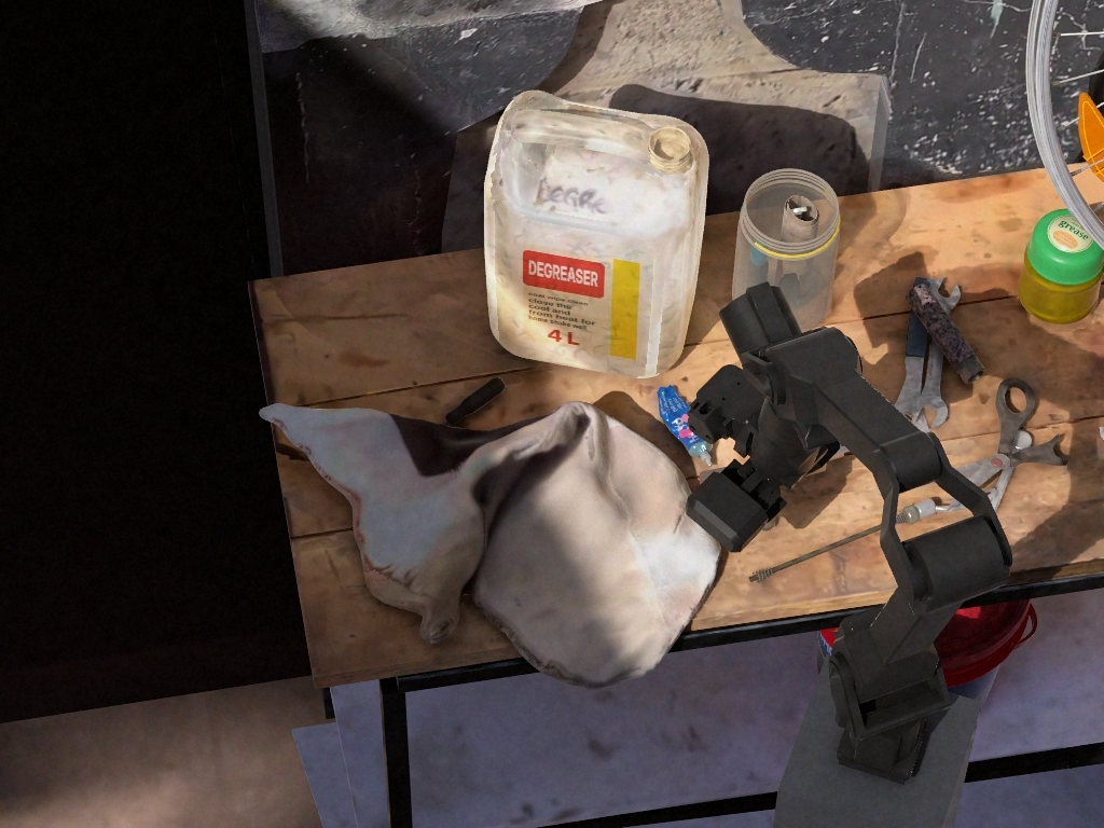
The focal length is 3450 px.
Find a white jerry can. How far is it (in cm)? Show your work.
Pixel: (568, 248)
Edge pixels: (484, 215), (700, 255)
Size in pixels = √((700 − 484)² + (255 − 215)²) = 220 px
Real size ≈ 19.3 cm
Distance = focal length × real size ÷ size in pixels = 3450 × 19.3 ÷ 220 = 302.7 cm
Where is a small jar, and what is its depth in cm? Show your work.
Pixel: (1054, 302)
Edge pixels: (1019, 278), (1097, 300)
Size in pixels = √((1097 − 1019)² + (300 − 278)²) = 81 px
Real size ≈ 7.4 cm
Distance = focal length × real size ÷ size in pixels = 3450 × 7.4 ÷ 81 = 315.2 cm
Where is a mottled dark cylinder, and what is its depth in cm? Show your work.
Pixel: (952, 349)
Edge pixels: (913, 288), (977, 379)
Size in pixels = √((977 − 913)² + (379 − 288)²) = 111 px
Real size ≈ 10.2 cm
Distance = focal length × real size ÷ size in pixels = 3450 × 10.2 ÷ 111 = 317.0 cm
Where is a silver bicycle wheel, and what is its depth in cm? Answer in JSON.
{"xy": [1044, 39], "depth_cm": 295.8}
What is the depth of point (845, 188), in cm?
341.5
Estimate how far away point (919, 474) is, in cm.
260.9
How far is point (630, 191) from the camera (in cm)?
295.1
